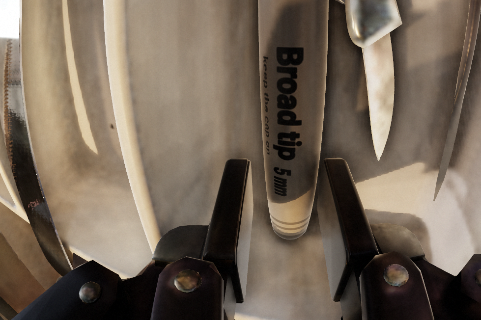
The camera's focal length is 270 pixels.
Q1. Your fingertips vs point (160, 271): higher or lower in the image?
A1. higher

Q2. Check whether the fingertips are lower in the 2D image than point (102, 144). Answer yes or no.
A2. yes

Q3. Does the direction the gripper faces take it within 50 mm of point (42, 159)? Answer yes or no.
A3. no

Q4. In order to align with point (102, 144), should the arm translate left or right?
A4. left

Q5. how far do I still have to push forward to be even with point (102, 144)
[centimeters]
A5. approx. 2.8 cm

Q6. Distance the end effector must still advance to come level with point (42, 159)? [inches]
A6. approx. 0.4 in

